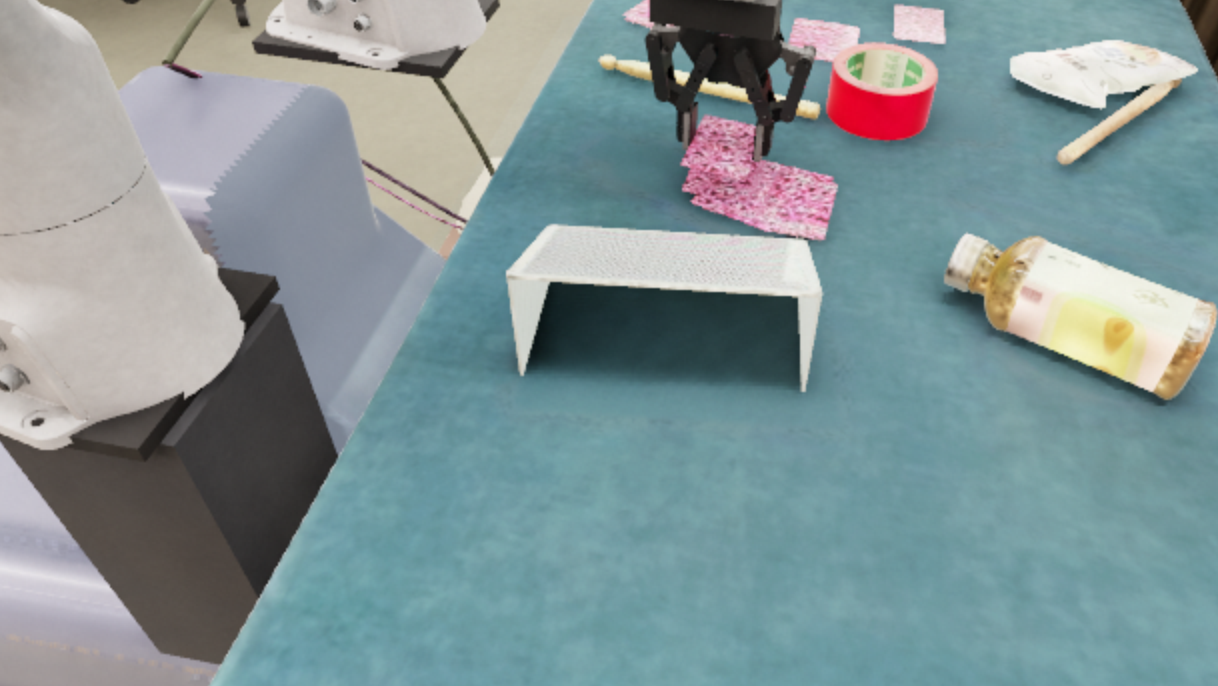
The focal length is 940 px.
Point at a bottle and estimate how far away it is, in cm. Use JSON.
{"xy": [1037, 287], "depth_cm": 66.3}
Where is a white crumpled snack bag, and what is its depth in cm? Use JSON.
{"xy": [1069, 69], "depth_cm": 94.5}
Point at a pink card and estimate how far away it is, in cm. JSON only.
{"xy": [731, 159], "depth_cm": 80.0}
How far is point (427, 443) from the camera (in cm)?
61.0
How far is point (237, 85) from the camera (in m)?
0.857
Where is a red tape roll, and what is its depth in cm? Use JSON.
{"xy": [875, 103], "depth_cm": 86.6}
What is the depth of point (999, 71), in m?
1.003
